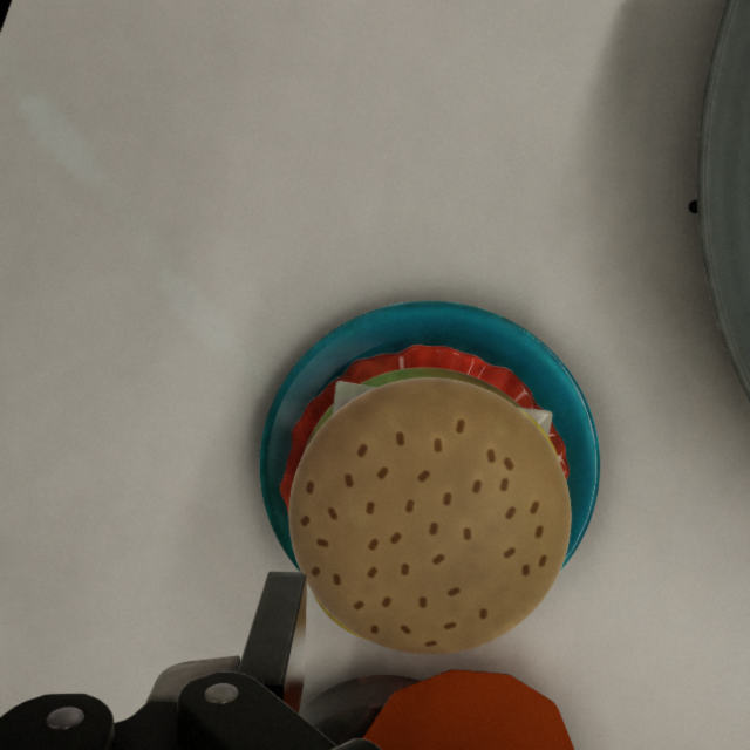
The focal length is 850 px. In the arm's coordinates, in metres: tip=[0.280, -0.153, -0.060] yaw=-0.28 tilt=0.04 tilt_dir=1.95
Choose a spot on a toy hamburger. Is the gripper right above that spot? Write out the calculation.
Toy hamburger: at (443, 456)
Going straight down, the gripper lands at: (516, 552)
Error right in the picture: about -0.017 m
Error up in the picture: about 0.021 m
Picture right, in the arm's axes = (cos(yaw), sin(yaw)) = (cos(-0.28), sin(-0.28)) = (0.961, -0.276)
Picture up, in the arm's axes = (-sin(yaw), cos(yaw)) = (0.276, 0.961)
Move = error right * picture right + error up * picture up = -0.017 * (0.961, -0.276) + 0.021 * (0.276, 0.961) = (-0.011, 0.025) m
Target = tip + move = (0.280, -0.153) + (-0.011, 0.025) = (0.269, -0.128) m
Distance to move = sqrt((-0.011)^2 + 0.025^2) = 0.027 m
Lined up (within 0.02 m)? 0.027 >= 0.02, so no
